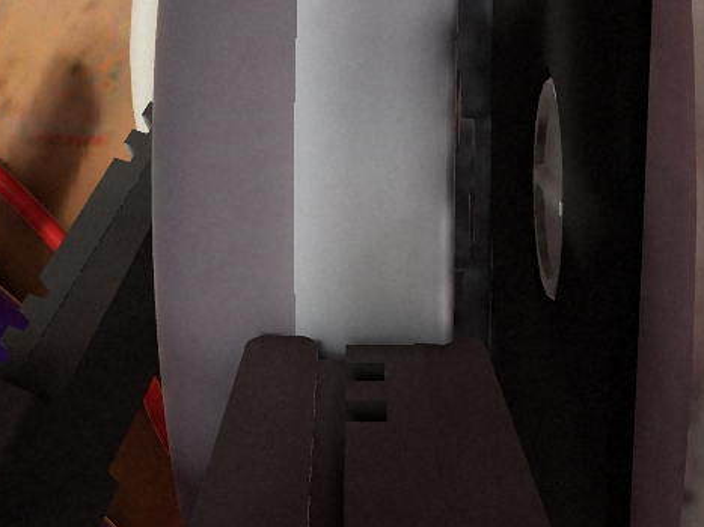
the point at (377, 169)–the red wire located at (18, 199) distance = 15.7 centimeters
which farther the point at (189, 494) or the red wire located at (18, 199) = the red wire located at (18, 199)
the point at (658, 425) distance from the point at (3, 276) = 16.4 centimeters
